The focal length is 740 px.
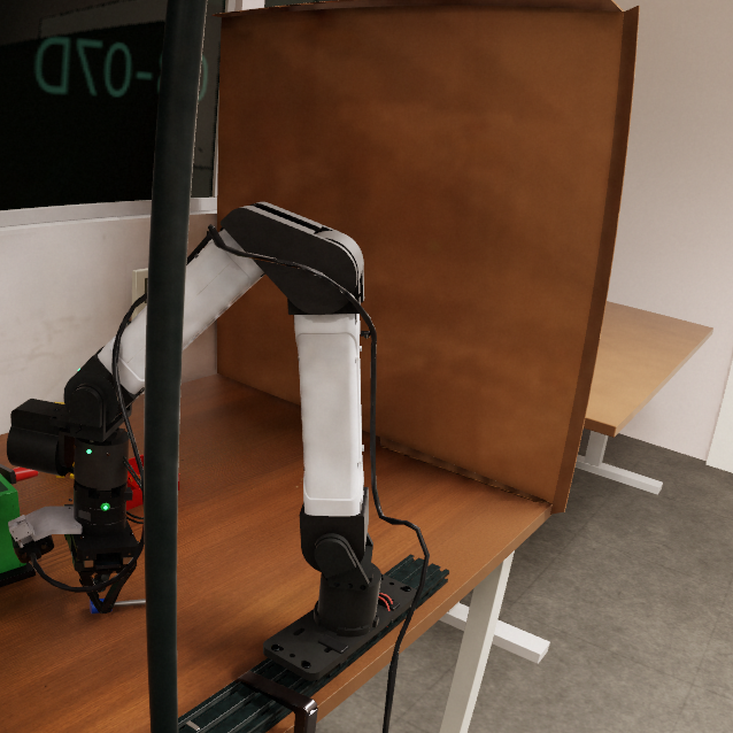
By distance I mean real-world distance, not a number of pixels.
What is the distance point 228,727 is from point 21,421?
0.369m

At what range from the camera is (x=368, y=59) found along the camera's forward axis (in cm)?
117.3

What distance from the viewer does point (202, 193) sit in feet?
4.968

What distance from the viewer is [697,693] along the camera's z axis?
175.7cm

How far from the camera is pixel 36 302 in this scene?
3.885 feet

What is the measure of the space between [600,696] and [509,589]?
52.6 centimetres

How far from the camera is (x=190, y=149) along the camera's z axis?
0.412 m

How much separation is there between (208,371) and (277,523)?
0.652 meters

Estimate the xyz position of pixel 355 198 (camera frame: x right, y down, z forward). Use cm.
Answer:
(-1.7, -29.3, 126.3)

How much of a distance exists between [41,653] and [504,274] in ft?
2.736

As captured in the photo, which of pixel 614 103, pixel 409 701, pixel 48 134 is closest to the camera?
pixel 614 103

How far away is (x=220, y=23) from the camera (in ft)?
4.658

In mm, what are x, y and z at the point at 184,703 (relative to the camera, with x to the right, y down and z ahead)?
(-174, 328, 650)

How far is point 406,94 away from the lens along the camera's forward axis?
3.765 feet

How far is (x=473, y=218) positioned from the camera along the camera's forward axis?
1.131m

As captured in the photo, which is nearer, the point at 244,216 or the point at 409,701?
the point at 244,216

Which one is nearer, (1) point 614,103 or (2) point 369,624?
(2) point 369,624
